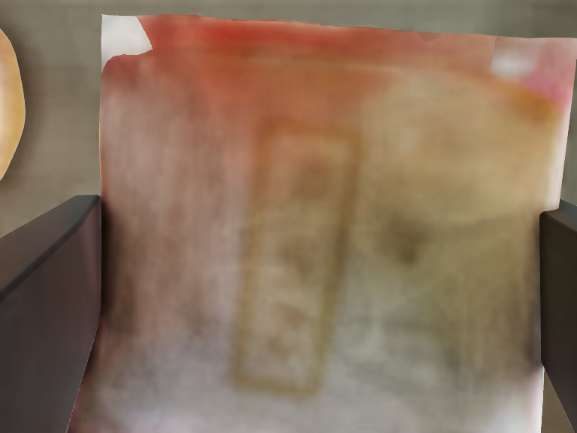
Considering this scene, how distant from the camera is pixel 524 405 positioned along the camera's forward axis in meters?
0.10

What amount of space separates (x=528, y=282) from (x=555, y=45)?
3.4 centimetres

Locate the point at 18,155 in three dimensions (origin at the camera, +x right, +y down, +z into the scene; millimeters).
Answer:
(-95, -21, 243)

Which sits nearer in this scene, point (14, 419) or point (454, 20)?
point (14, 419)

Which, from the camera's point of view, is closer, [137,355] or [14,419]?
[14,419]

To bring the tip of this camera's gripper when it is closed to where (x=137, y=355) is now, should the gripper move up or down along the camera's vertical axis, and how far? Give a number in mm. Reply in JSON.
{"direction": "down", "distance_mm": 20}

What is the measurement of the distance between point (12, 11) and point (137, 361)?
179mm

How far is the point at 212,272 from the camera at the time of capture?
0.320 feet

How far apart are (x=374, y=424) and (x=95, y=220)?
0.169ft

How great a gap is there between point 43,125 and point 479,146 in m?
0.18

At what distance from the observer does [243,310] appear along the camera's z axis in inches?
3.87

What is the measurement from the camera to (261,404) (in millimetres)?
102

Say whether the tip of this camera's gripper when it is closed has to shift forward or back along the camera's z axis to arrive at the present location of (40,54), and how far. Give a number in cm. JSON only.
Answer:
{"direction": "forward", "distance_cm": 12.5}

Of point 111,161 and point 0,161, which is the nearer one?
point 111,161

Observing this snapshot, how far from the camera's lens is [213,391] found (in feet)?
0.34

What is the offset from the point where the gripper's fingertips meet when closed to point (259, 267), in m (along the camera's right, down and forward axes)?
(-0.006, 0.006, -0.017)

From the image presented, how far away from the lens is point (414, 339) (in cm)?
10.0

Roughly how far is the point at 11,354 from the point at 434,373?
0.06 meters

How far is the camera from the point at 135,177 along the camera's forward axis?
103 mm

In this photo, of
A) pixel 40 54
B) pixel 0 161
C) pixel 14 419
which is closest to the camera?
pixel 14 419

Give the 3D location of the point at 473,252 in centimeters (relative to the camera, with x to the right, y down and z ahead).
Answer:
(2.7, 0.5, 9.9)

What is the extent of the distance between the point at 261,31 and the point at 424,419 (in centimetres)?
6.1

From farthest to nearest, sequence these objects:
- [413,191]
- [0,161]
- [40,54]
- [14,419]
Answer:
[40,54] > [0,161] > [413,191] > [14,419]

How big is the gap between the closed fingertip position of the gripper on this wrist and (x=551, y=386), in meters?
0.15

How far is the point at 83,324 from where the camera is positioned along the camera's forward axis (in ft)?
0.32

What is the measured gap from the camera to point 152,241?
0.10 metres

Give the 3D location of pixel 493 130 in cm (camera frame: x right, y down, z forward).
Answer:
(3.0, -1.2, 9.9)
